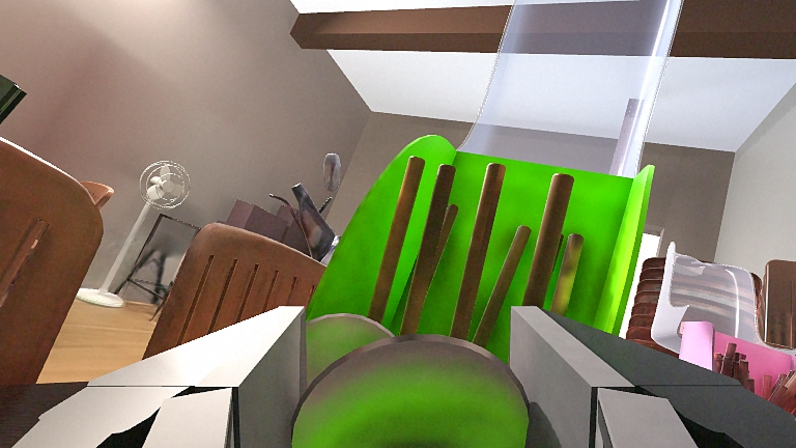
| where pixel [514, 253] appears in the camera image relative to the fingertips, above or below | above |
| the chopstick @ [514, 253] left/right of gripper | right |
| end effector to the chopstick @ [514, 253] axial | 3.8 inches |
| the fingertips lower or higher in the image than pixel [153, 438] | higher |
